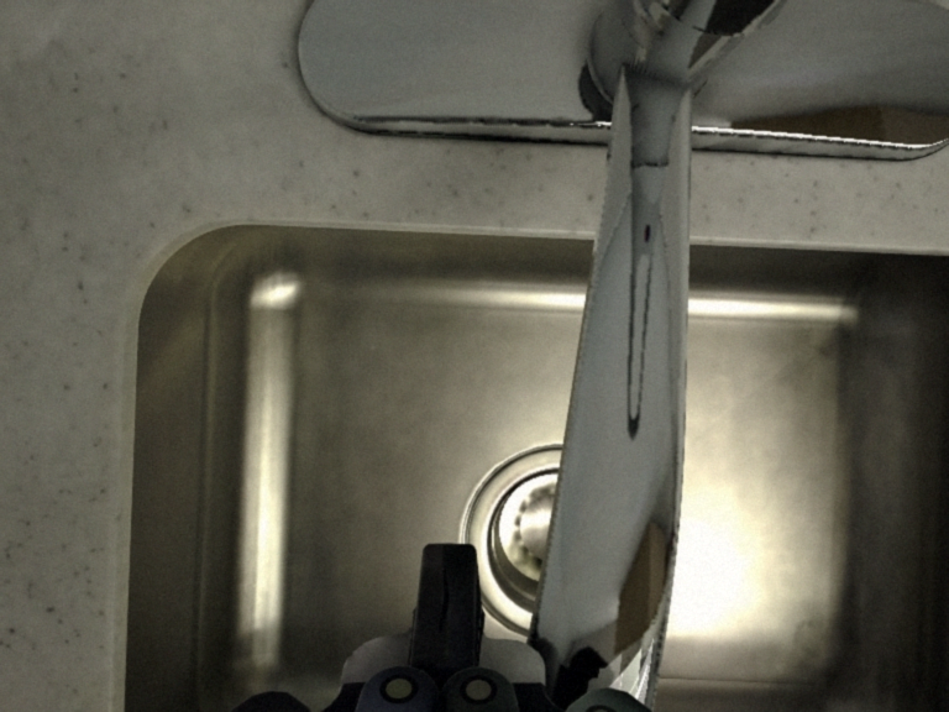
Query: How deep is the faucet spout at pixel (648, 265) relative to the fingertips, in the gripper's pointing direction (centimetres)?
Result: 4.0
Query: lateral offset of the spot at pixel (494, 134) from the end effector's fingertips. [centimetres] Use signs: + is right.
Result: 1.3
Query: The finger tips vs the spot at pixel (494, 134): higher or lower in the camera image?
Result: lower
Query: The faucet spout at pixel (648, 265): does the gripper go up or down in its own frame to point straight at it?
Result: up
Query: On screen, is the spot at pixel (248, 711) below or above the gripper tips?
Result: below
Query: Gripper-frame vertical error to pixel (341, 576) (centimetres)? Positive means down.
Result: 16.9
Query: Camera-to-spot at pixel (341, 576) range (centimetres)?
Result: 42.9
